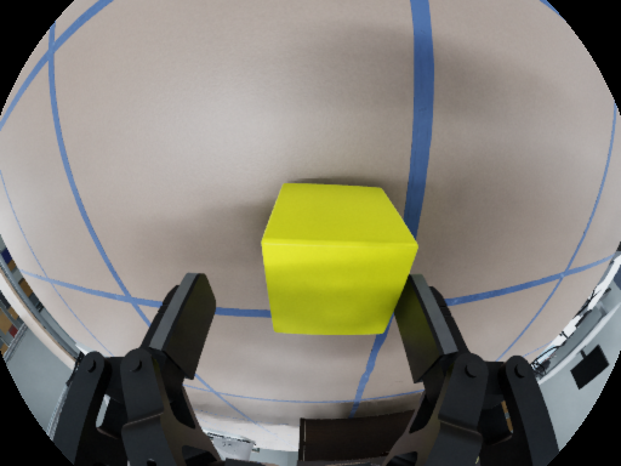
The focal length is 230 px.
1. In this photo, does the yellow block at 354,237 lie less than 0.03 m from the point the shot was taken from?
nope
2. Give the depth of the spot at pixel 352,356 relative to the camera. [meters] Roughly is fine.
0.20 m from the camera.
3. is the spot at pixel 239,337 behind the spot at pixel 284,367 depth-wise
nope
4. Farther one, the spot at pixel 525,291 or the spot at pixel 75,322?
The spot at pixel 75,322 is further away.
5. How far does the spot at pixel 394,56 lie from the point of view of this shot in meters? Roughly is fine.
Its depth is about 0.07 m.
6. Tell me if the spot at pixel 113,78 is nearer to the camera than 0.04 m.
nope
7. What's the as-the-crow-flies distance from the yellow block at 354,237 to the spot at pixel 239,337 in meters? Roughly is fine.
Around 0.17 m, point to point.
